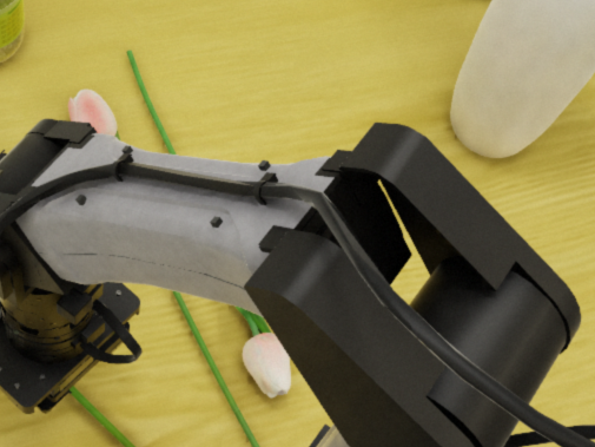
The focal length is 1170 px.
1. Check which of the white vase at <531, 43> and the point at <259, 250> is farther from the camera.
The white vase at <531, 43>.
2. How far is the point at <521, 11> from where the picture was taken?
~839 millimetres.
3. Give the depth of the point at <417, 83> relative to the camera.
~1021 millimetres.
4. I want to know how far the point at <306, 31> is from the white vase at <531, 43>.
~242 millimetres.
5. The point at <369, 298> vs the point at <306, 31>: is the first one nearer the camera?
Yes.
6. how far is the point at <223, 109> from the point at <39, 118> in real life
~150 millimetres.
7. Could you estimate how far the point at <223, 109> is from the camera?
~972 millimetres.
